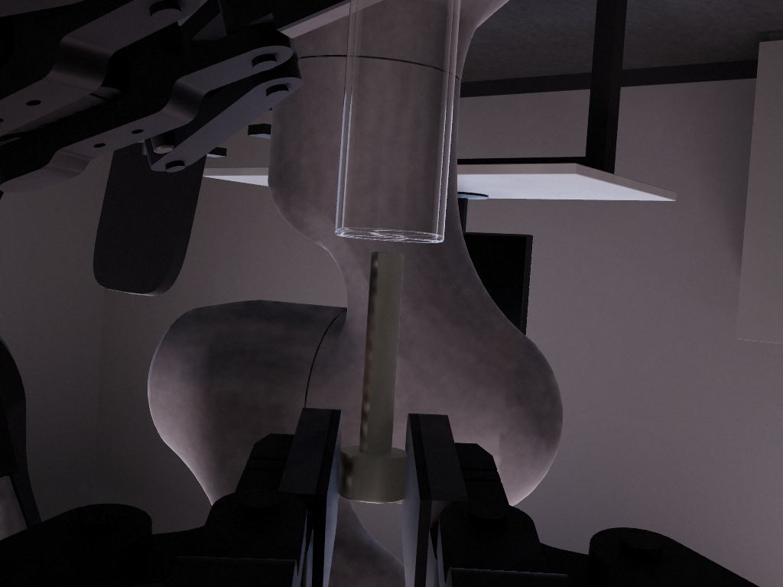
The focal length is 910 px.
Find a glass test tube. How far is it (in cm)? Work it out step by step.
Pixel: (415, 115)
Edge pixels: (342, 115), (451, 122)
Apparent size = sqrt((451 - 342)^2 + (122 - 115)^2) = 109 px
Actual size: about 1.8 cm
Distance = focal length * actual size / apparent size = 910 * 1.8 / 109 = 15.0 cm
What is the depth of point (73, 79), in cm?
15.3
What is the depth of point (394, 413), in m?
0.48
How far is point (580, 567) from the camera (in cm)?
11.4
